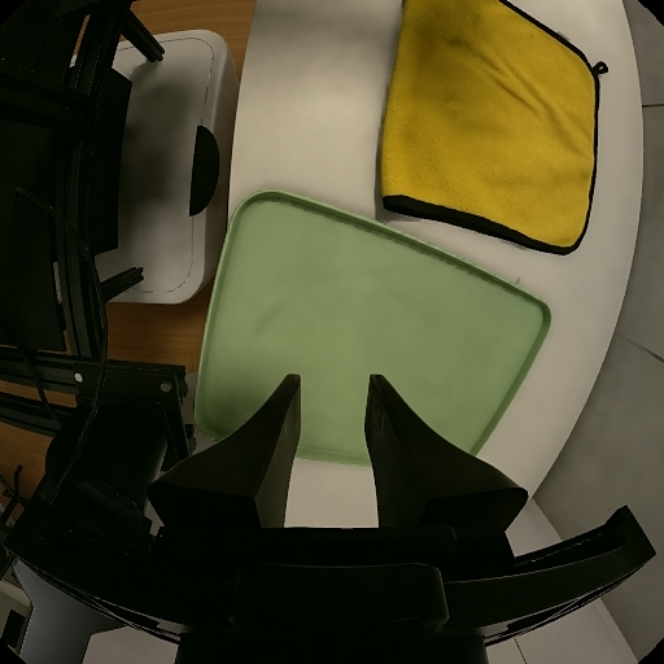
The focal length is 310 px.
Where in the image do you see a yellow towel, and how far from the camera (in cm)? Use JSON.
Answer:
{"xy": [521, 105], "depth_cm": 21.8}

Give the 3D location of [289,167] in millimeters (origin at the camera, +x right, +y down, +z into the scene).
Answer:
(-35, -137, 233)

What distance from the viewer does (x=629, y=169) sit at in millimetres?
260

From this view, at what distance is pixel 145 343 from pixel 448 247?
3.659ft

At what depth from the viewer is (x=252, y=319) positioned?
0.277 m

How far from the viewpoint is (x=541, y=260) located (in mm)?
296

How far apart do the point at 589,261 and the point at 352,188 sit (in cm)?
33.1

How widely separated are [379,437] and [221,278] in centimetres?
20.7

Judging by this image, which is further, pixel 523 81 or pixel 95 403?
pixel 523 81

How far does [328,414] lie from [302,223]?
0.198 m

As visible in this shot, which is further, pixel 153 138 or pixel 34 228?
pixel 153 138

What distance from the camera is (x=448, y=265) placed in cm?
28.2

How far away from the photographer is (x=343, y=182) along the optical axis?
244 mm

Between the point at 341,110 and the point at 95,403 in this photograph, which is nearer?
the point at 95,403

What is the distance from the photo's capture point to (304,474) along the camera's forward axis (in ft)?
1.199

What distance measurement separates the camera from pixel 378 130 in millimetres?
229

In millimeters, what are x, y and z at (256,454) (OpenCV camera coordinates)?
(-17, 27, 64)

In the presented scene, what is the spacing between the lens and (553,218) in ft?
0.881
